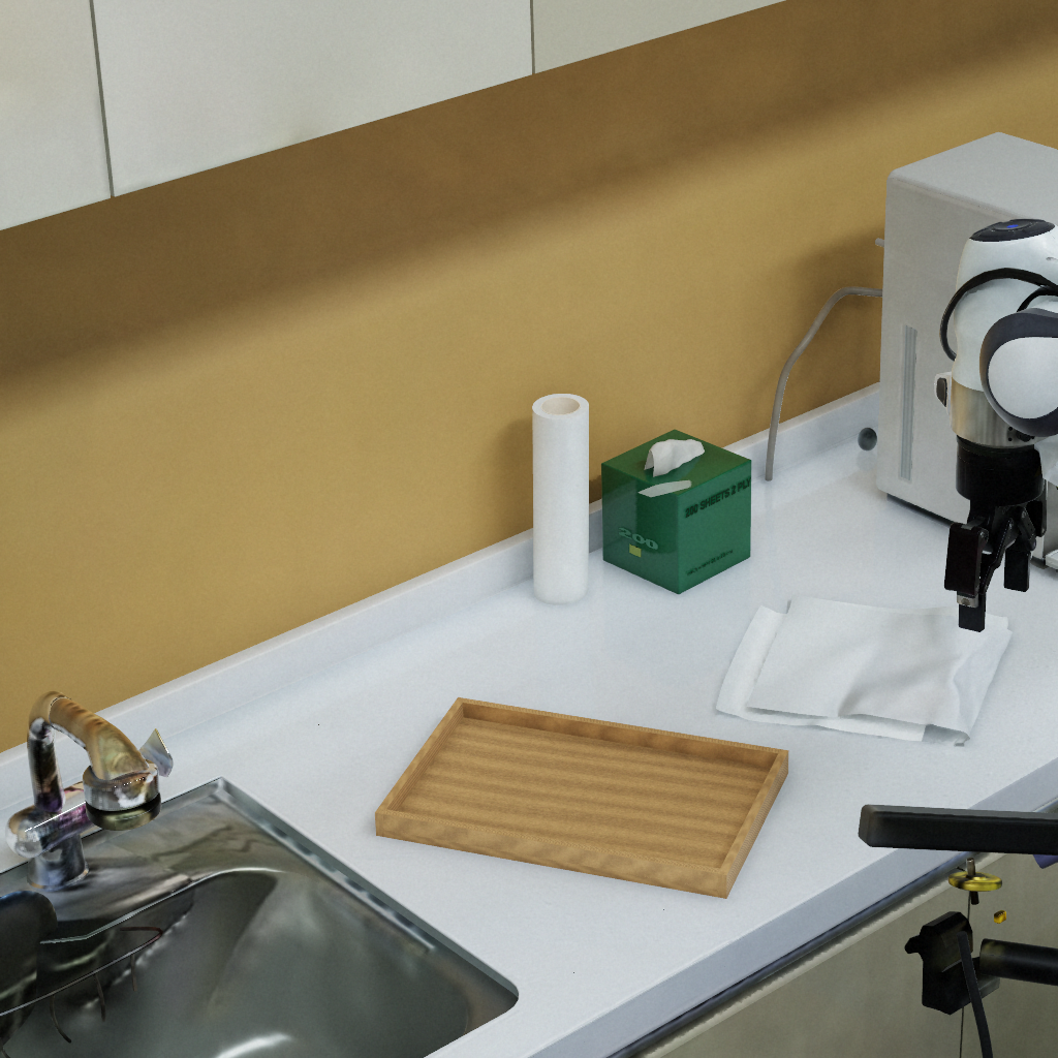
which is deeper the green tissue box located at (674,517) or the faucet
The green tissue box
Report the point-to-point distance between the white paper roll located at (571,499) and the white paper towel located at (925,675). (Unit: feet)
1.3 ft
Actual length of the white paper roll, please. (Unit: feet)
0.7 ft
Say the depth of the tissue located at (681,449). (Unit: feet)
9.2 ft
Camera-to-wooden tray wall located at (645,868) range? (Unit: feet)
7.7 ft
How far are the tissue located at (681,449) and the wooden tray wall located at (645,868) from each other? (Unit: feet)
2.0 ft
